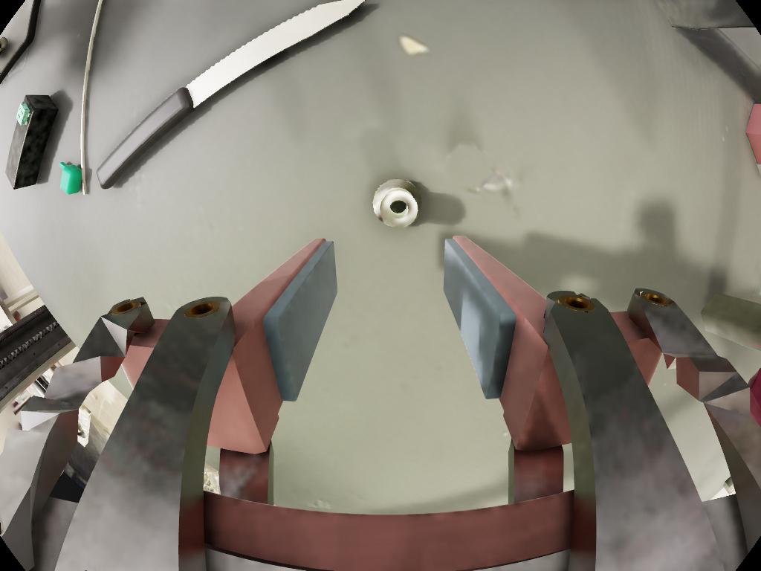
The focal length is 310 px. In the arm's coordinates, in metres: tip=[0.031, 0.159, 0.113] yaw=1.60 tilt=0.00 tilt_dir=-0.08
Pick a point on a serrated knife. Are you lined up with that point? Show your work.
Serrated knife: pixel (293, 30)
Where the gripper would land: (389, 233)
Gap right in the image ≈ -0.045 m
Gap up in the image ≈ 0.111 m
Image right, in the arm's axes = (cos(yaw), sin(yaw)) = (cos(1.60), sin(1.60)) = (-0.029, 1.000)
Image up, in the arm's axes = (-sin(yaw), cos(yaw)) = (-1.000, -0.029)
Move = gap right * image right + gap up * image up = -0.045 * (-0.029, 1.000) + 0.111 * (-1.000, -0.029) = (-0.110, -0.048) m
Target = tip + move = (0.031, 0.159) + (-0.110, -0.048) = (-0.079, 0.111) m
Length of the move = sqrt((-0.110)^2 + (-0.048)^2) = 0.120 m
Lined up (within 0.02 m)? 0.120 >= 0.02, so no
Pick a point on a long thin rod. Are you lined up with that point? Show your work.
Long thin rod: pixel (84, 166)
Where the gripper would land: (389, 233)
Gap right in the image ≈ -0.215 m
Gap up in the image ≈ 0.068 m
Image right, in the arm's axes = (cos(yaw), sin(yaw)) = (cos(1.60), sin(1.60)) = (-0.029, 1.000)
Image up, in the arm's axes = (-sin(yaw), cos(yaw)) = (-1.000, -0.029)
Move = gap right * image right + gap up * image up = -0.215 * (-0.029, 1.000) + 0.068 * (-1.000, -0.029) = (-0.062, -0.217) m
Target = tip + move = (0.031, 0.159) + (-0.062, -0.217) = (-0.031, -0.058) m
Length of the move = sqrt((-0.062)^2 + (-0.217)^2) = 0.226 m
Lined up (within 0.02 m)? 0.226 >= 0.02, so no
